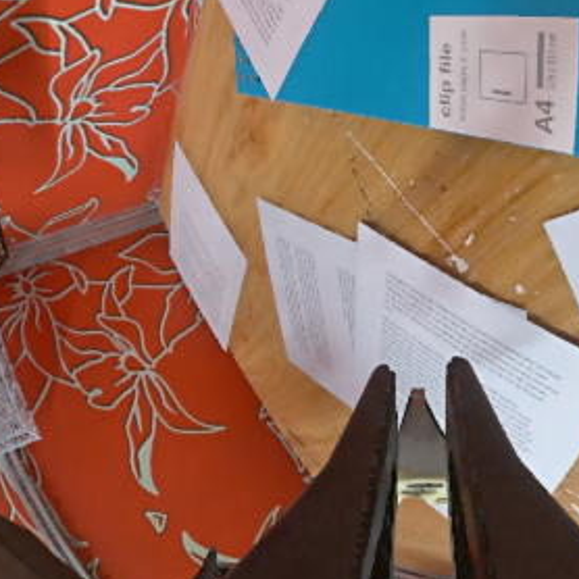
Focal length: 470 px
- Compute the depth of pixel [190, 561] in camera coordinates. (in millimeters)
- 701 mm
- Compute the depth of the white paper sheet at [207, 242] in camera coordinates. (in millimeters)
- 656 mm
- Compute the depth of pixel [288, 159] in camera coordinates. (in millimeters)
- 395 mm
- Compute the depth of pixel [51, 51] in camera coordinates. (in millimeters)
- 427 mm
- Compute the depth of pixel [200, 342] in camera coordinates. (in millimeters)
- 843 mm
